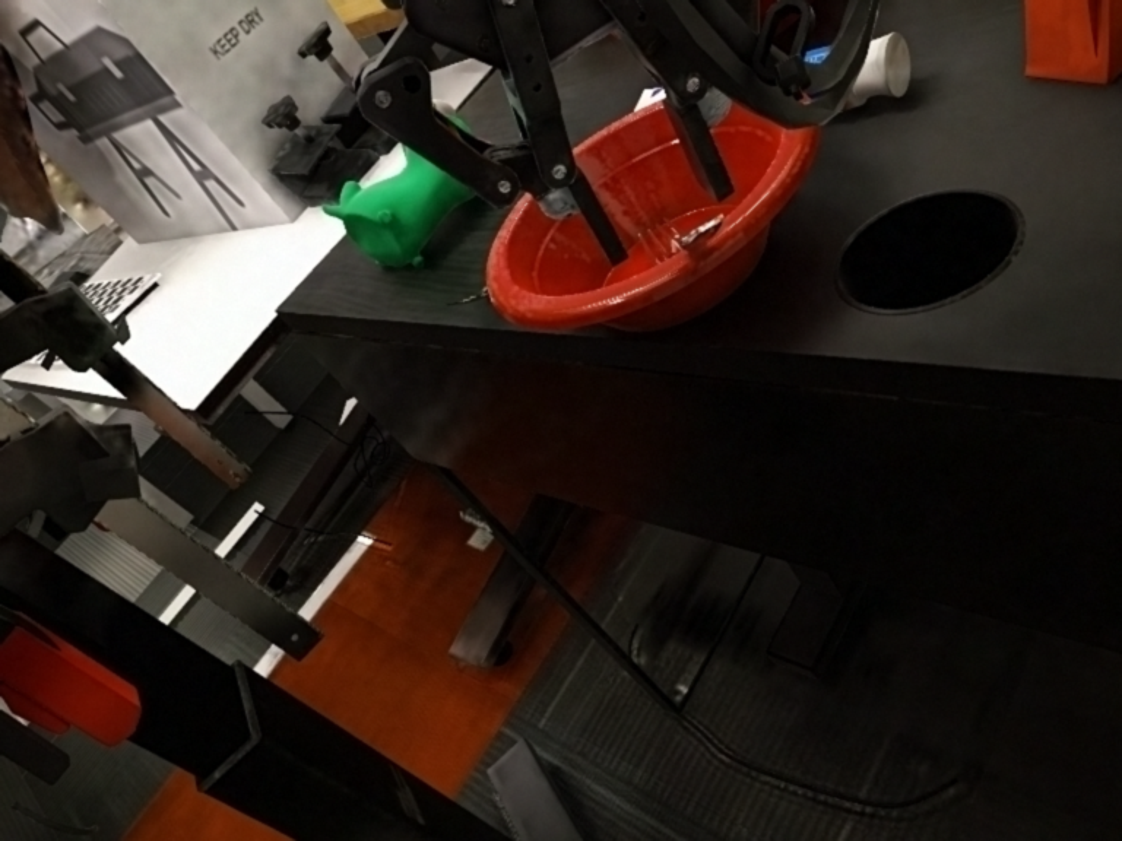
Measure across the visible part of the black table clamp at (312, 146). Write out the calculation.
Physical span ≈ 9.9 cm
Opposite edges: (281, 182), (332, 124)
Span in pixels = √((332 - 281)² + (182 - 124)²) = 77 px
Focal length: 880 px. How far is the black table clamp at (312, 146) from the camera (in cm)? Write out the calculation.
Distance = focal length × physical span / span in pixels = 880 × 9.9 / 77 = 113.1 cm
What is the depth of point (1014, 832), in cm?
86.6
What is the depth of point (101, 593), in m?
0.525
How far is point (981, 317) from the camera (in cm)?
32.7
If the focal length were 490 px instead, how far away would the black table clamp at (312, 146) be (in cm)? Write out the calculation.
Distance = focal length × physical span / span in pixels = 490 × 9.9 / 77 = 63.0 cm
